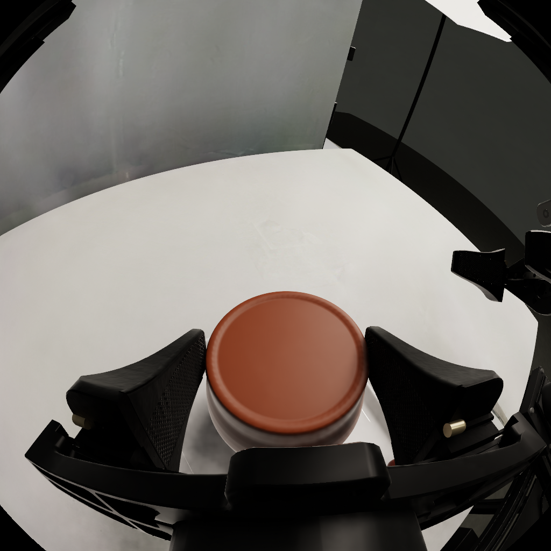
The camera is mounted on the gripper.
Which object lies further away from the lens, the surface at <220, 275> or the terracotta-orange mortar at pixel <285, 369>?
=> The surface at <220, 275>.
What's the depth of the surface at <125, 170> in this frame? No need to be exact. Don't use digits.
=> Forty-seven centimetres.
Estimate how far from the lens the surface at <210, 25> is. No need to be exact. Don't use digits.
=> Thirty-one centimetres.
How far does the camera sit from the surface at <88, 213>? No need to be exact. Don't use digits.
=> Thirty-one centimetres.
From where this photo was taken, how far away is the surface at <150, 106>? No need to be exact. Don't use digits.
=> Thirty-nine centimetres.
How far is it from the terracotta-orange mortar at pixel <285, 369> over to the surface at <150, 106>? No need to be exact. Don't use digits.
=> Fifty-six centimetres.
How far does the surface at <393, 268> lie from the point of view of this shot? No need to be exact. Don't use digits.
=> Thirty-four centimetres.
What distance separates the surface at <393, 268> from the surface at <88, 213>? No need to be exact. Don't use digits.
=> Forty-nine centimetres.
